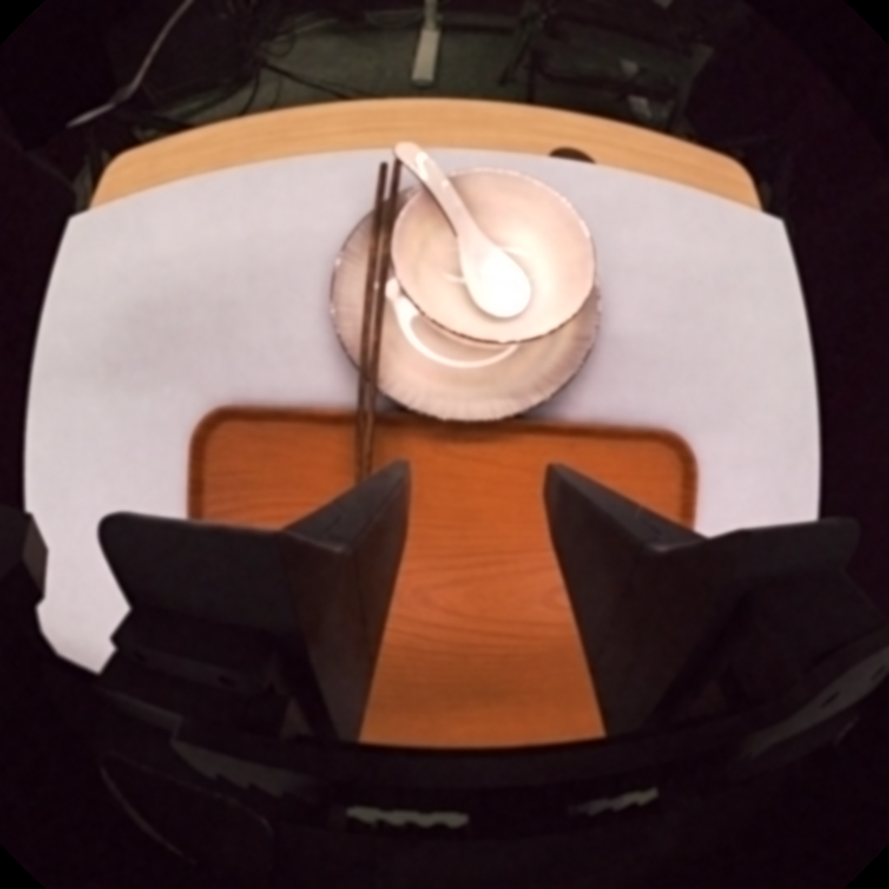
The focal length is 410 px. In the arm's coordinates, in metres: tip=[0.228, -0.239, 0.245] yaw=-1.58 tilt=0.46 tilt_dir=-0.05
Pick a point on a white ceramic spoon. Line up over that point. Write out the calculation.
White ceramic spoon: at (503, 282)
Spot straight below the gripper: (453, 469)
Offset right in the image ≈ 0.030 m
Offset up in the image ≈ 0.126 m
Image right, in the arm's axes = (cos(yaw), sin(yaw)) = (cos(-1.58), sin(-1.58)) = (-0.009, -1.000)
Image up, in the arm's axes = (-sin(yaw), cos(yaw)) = (1.000, -0.009)
Move = offset right · image right + offset up · image up = 0.030 · (-0.009, -1.000) + 0.126 · (1.000, -0.009) = (0.126, -0.031) m
Target = tip + move = (0.228, -0.239) + (0.126, -0.031) = (0.354, -0.270) m
Distance to move = √(0.126² + (-0.031)²) = 0.130 m
Lined up before moving (within 0.02 m)? 0.130 ≥ 0.02, so no
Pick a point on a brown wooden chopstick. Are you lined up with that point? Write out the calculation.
Brown wooden chopstick: at (358, 476)
Spot straight below the gripper: (453, 469)
Offset right in the image ≈ -0.057 m
Offset up in the image ≈ -0.005 m
Image right, in the arm's axes = (cos(yaw), sin(yaw)) = (cos(-1.58), sin(-1.58)) = (-0.009, -1.000)
Image up, in the arm's axes = (-sin(yaw), cos(yaw)) = (1.000, -0.009)
Move = offset right · image right + offset up · image up = -0.057 · (-0.009, -1.000) + (-0.005) · (1.000, -0.009) = (-0.004, 0.057) m
Target = tip + move = (0.228, -0.239) + (-0.004, 0.057) = (0.224, -0.182) m
Distance to move = √((-0.004)² + 0.057²) = 0.057 m
Lined up (within 0.02 m)? 0.057 ≥ 0.02, so no
